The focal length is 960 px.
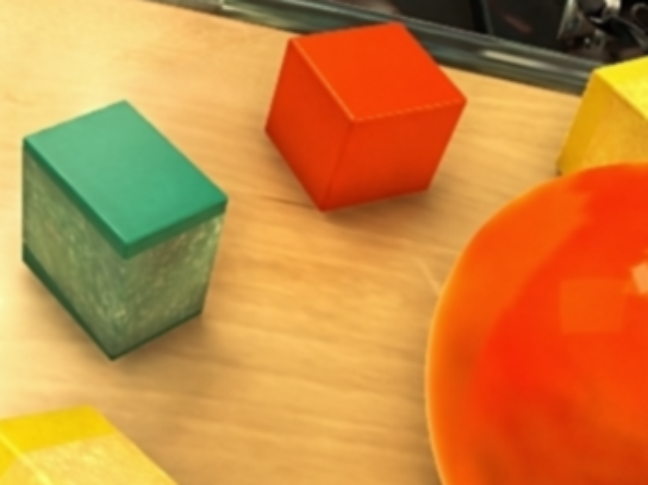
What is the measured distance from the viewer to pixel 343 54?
230 mm

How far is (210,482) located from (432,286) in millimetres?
77

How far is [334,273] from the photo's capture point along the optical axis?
0.717 ft

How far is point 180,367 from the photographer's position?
0.618 feet

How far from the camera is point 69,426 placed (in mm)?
137

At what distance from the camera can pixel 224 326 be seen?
0.653 feet

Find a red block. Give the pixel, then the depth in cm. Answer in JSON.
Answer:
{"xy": [347, 121], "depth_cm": 21.5}

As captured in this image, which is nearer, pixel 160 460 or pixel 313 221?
pixel 160 460

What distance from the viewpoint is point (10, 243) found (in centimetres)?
20.1

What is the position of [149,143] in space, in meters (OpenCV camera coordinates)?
(-0.033, -0.019, 0.181)

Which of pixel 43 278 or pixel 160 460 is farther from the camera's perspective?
pixel 43 278

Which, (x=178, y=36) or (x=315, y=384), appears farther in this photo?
(x=178, y=36)

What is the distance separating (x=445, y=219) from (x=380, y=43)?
0.04 meters

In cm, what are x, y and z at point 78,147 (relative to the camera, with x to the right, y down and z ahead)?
(-4.5, -1.8, 17.6)

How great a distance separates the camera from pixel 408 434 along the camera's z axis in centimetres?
19.1

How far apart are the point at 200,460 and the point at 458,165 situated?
0.12m

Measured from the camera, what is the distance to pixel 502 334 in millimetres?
140

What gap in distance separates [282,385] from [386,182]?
2.58 inches
